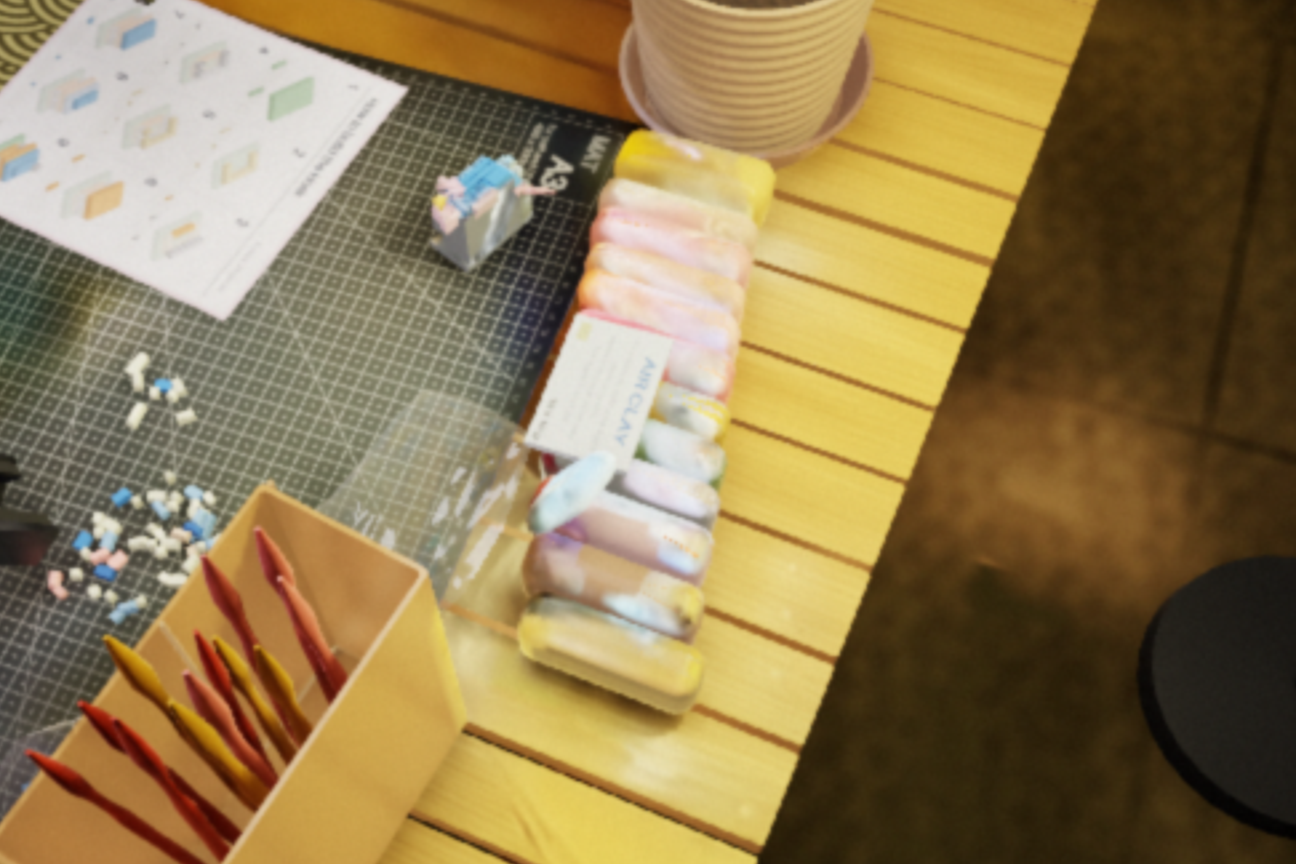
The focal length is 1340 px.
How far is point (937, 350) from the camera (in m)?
0.640
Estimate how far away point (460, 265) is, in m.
0.659
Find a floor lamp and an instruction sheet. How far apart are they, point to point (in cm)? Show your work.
Floor lamp: at (1294, 657), depth ≈ 84.1 cm
Instruction sheet: at (121, 150), depth ≈ 70.0 cm
Gap across the image ≈ 74.3 cm
Depth gap = 84.1 - 70.0 = 14.1 cm
Straight-line distance = √(gap across the image² + depth gap²) = √(74.3² + 14.1²) = 75.6 cm
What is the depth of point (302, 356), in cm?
64.4
